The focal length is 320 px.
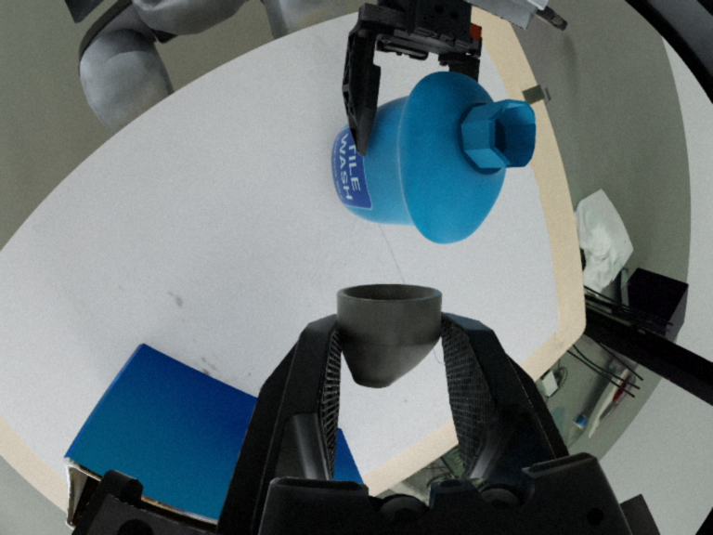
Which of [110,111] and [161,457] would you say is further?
[110,111]

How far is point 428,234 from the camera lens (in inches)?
5.85

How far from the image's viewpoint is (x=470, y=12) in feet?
0.428

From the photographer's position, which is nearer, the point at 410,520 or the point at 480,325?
the point at 410,520

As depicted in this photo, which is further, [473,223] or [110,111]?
[110,111]

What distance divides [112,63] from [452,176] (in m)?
0.329

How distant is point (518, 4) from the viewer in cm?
9.0

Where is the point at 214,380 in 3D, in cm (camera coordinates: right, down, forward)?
(-14.2, 11.3, 28.2)

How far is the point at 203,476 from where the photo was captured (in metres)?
0.170

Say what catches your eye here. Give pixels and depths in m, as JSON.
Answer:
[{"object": "blue detergent bottle", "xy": [440, 189], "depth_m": 0.127}]

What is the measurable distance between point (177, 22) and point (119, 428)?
349 mm

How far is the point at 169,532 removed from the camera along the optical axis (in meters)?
0.024

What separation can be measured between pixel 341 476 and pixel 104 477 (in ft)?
0.951

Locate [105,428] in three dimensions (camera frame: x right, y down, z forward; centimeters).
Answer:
(-16.7, 10.7, 14.4)

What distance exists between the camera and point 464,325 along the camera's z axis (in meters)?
0.079

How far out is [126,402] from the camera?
7.02 inches

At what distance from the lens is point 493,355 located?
0.064 metres
